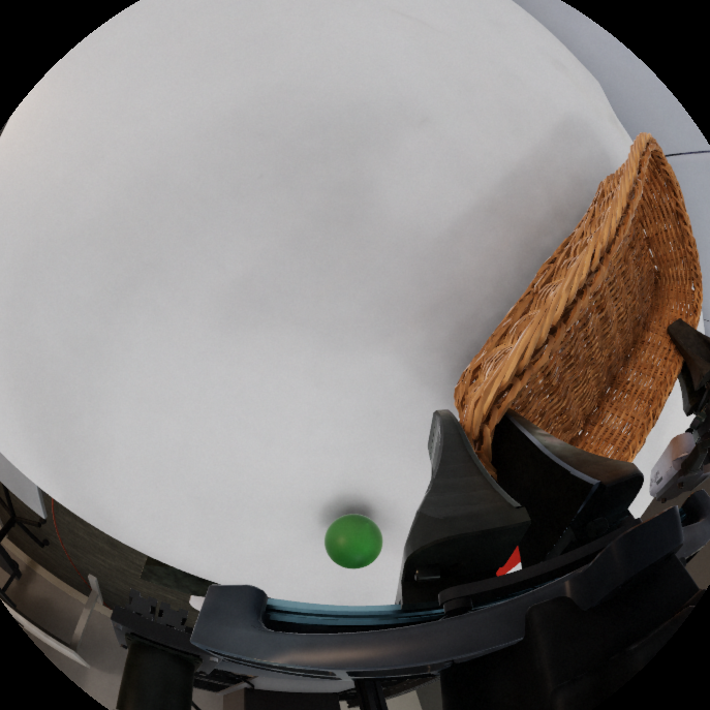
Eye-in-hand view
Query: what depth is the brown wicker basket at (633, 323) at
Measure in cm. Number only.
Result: 17.5
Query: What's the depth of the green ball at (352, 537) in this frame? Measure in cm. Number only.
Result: 17.2
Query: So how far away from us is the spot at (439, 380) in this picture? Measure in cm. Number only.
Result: 18.7
